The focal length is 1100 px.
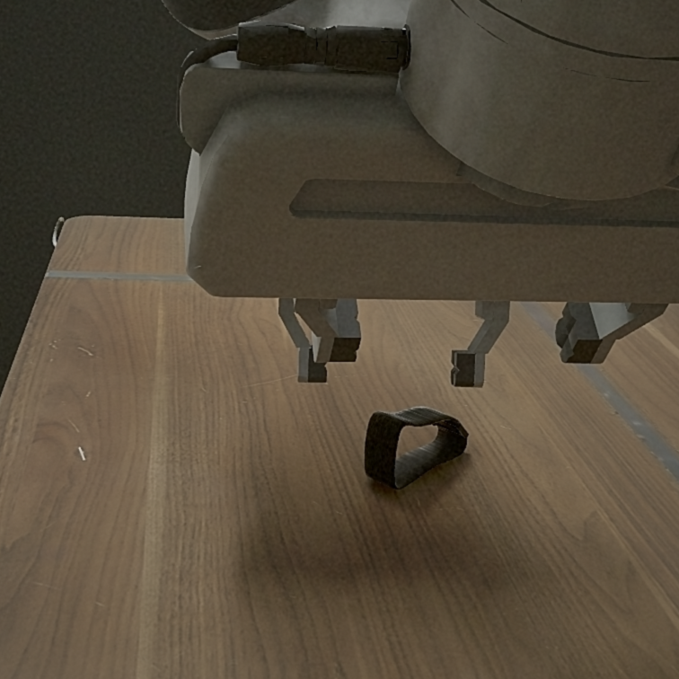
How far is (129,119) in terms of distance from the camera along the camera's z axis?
2.329 m

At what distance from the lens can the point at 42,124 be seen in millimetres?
2307

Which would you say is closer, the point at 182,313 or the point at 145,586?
the point at 145,586

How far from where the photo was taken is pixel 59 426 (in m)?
0.753

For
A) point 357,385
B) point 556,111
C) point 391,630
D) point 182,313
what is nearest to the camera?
point 556,111

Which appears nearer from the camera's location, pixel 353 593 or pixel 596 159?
pixel 596 159

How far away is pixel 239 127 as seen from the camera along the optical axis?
0.953 ft

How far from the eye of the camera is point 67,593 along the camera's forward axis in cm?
57.4

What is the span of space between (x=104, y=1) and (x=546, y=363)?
162.6 cm

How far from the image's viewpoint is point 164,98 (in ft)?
7.623

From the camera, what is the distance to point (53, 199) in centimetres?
236.8

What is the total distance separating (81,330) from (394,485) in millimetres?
353

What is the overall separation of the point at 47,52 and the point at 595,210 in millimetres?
2115

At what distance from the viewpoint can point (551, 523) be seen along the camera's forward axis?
677 mm

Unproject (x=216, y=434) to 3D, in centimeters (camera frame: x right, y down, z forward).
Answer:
(-8.5, 6.5, 75.8)

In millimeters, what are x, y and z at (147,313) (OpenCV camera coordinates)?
(-169, -23, 970)

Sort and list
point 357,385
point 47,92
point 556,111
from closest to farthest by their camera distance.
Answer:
point 556,111 < point 357,385 < point 47,92

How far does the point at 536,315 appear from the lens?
103.5 cm

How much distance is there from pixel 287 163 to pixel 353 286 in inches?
2.23

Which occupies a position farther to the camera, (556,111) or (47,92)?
(47,92)

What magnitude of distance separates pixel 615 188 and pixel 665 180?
0.017 meters

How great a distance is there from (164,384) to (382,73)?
0.563 m

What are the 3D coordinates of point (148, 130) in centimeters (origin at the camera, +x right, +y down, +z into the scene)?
(-40.7, -44.5, 234.3)
